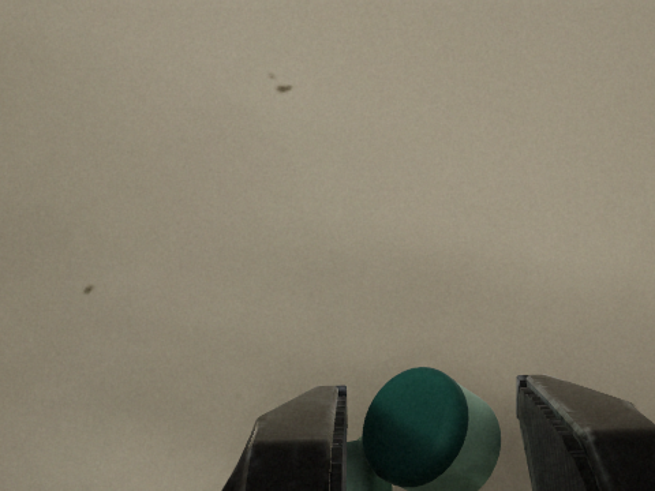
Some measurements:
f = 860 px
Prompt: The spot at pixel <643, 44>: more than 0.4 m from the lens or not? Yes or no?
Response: no

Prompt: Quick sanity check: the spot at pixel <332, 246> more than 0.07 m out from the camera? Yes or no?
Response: yes

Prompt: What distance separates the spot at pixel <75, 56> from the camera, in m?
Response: Approximately 0.188 m.

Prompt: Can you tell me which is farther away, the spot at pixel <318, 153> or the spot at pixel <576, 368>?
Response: The spot at pixel <318, 153> is further away.

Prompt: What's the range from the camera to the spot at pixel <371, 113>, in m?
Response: 0.174 m or so.

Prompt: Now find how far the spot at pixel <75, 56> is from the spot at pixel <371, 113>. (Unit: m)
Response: I get 0.066 m.

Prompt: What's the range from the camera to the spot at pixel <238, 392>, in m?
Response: 0.153 m.

